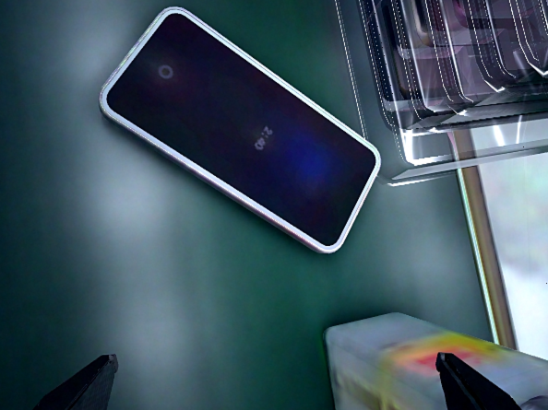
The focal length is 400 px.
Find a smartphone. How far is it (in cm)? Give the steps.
Location: (212, 131)
Endpoints: (128, 52), (360, 207)
Size in the image = √((360 − 128)² + (207 − 52)²) = 279 px
Physical size ≈ 15.7 cm
Depth = focal length × physical size ÷ size in the image = 400 × 15.7 ÷ 279 = 22.5 cm
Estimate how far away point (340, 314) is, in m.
0.241
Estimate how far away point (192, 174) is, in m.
0.223
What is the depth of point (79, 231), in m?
0.202
